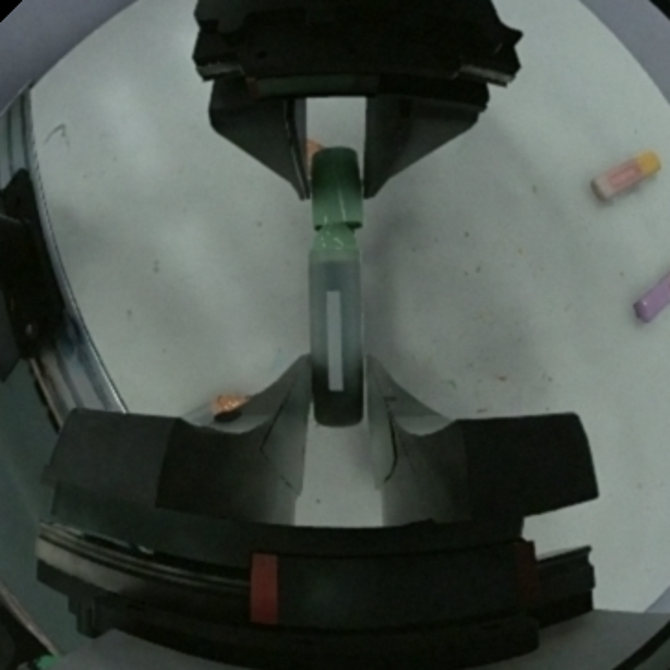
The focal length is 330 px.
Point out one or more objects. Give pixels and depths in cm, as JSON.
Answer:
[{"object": "grey green pen", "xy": [331, 270], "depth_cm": 14.1}, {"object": "pinkish pen", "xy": [634, 174], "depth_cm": 18.9}, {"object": "purple pen cap", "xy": [645, 311], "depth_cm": 19.1}, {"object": "green pen cap", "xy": [327, 187], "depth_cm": 13.9}]

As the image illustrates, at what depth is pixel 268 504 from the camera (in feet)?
0.245

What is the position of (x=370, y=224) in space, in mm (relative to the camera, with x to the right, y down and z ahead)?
(23, -74, 214)

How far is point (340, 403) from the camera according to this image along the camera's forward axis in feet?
0.461

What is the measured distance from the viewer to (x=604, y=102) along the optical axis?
0.204 metres

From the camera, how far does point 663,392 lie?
207mm

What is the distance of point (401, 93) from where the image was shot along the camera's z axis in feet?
0.220

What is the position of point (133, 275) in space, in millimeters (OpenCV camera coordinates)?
(-154, -46, 220)

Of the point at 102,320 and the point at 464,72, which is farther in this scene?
the point at 102,320

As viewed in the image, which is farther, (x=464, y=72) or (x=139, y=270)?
(x=139, y=270)

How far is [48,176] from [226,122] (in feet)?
1.045

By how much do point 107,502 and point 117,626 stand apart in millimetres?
14

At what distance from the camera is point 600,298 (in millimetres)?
209

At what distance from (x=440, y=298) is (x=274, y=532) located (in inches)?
8.10

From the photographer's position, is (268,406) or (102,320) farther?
(102,320)

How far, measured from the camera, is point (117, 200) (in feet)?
0.722

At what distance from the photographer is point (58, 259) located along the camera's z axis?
22.3 centimetres

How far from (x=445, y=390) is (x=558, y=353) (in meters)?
0.096
